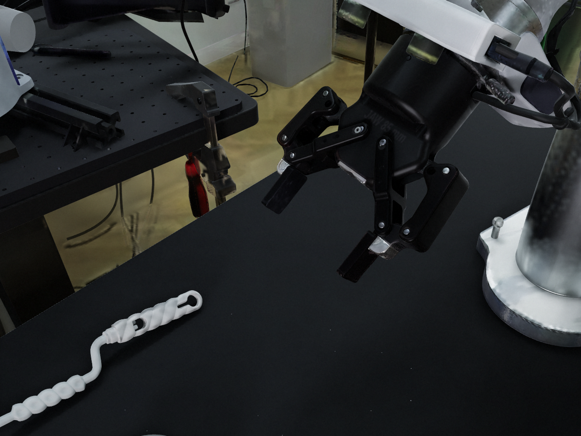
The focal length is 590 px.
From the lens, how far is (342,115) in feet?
1.47

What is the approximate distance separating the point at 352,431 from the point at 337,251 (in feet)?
0.74

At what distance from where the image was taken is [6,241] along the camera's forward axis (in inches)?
28.28

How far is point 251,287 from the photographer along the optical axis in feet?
2.11

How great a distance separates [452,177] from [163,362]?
1.116 feet

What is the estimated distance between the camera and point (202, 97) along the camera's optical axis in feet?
2.31

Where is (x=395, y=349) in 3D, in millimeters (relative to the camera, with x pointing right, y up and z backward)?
(102, -127, -573)

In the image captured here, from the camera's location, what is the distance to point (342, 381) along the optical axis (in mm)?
548

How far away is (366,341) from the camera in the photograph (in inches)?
22.90

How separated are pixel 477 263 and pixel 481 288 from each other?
0.04 meters

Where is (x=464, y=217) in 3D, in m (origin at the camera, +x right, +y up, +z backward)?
(0.212, 0.000, -0.719)

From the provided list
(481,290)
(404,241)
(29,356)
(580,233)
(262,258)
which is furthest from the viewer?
(262,258)

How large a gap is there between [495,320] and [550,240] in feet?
0.32

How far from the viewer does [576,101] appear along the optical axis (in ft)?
1.35

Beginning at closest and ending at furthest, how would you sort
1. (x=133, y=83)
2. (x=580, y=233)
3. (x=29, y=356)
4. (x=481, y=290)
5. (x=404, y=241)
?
(x=404, y=241), (x=580, y=233), (x=29, y=356), (x=481, y=290), (x=133, y=83)

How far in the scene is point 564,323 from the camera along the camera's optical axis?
0.56 meters

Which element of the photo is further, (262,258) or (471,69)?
(262,258)

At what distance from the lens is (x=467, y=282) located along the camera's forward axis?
637 millimetres

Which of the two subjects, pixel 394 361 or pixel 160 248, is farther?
pixel 160 248

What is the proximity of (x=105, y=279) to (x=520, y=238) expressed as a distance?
0.45 metres

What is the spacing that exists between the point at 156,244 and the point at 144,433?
0.810 feet

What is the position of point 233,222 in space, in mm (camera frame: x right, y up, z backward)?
(-71, -5, -729)

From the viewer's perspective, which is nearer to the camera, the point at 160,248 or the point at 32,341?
the point at 32,341
